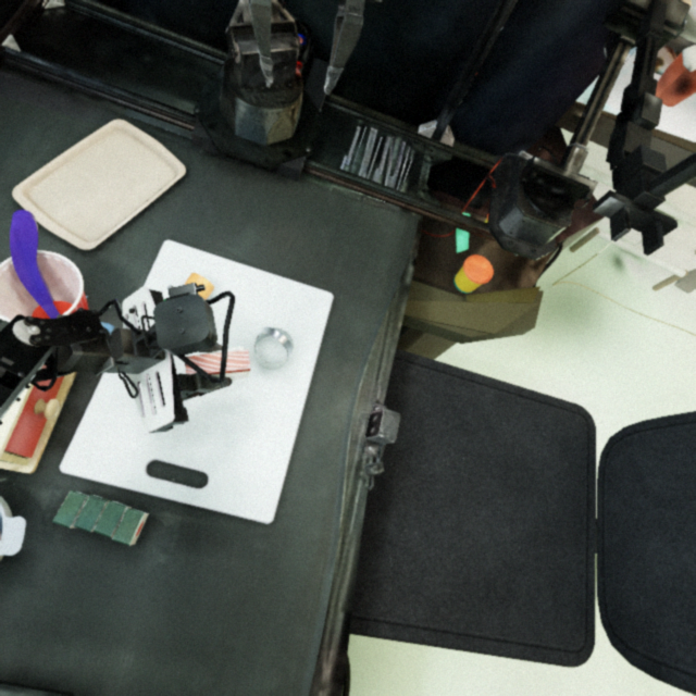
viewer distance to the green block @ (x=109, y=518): 53.9 centimetres
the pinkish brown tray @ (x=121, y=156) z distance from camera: 74.1 centimetres
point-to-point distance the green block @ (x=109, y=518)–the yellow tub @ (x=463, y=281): 77.3 centimetres
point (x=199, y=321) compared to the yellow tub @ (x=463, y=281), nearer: point (x=199, y=321)
